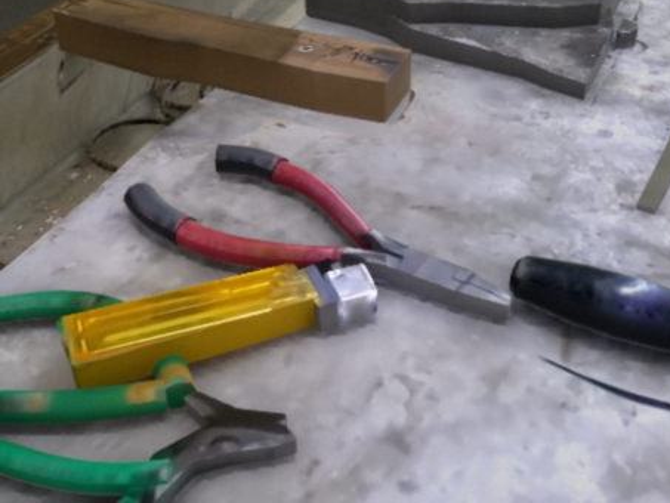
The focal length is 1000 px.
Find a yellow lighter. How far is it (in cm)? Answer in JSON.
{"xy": [326, 305], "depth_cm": 29.5}
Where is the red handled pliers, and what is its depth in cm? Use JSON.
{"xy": [435, 271], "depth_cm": 31.7}
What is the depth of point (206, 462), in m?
0.252
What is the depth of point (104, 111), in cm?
65.8
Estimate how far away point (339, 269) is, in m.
0.310
